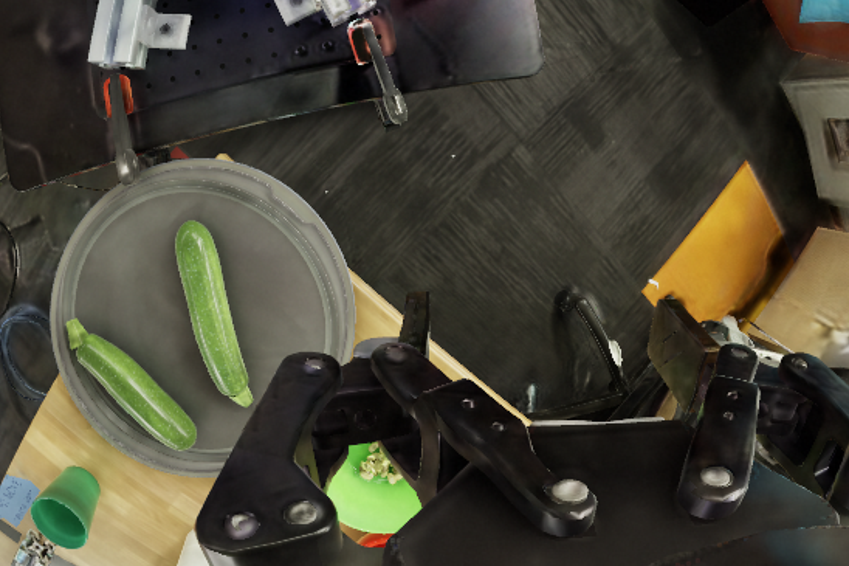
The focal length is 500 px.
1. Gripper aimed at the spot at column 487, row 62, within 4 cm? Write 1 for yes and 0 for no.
0
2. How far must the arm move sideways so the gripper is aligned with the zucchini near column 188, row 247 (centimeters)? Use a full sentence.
The lateral move that lines the hand up with the zucchini near column 188, row 247 is 27.5 cm left.
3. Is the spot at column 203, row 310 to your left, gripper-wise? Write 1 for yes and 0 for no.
1
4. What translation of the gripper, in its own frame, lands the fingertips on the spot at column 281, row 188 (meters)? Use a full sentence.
In the end effector's frame, the offset from the fingertips to the spot at column 281, row 188 is 0.195 m left, 0.017 m down and 0.295 m forward.
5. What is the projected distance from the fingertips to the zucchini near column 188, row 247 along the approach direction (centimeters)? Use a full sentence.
The forward offset of the zucchini near column 188, row 247 from the gripper's fingertips along the approach axis is 23.9 cm.
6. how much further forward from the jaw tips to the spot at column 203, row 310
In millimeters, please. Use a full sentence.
The gripper's remaining advance to be level with the spot at column 203, row 310 is 229 mm.
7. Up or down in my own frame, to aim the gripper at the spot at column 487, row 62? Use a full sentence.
In the gripper frame, pointing straight at the spot at column 487, row 62 requires the gripper to move up.
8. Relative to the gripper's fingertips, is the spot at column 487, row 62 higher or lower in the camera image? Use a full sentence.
In the camera image, the spot at column 487, row 62 appears higher than the gripper's fingertips.
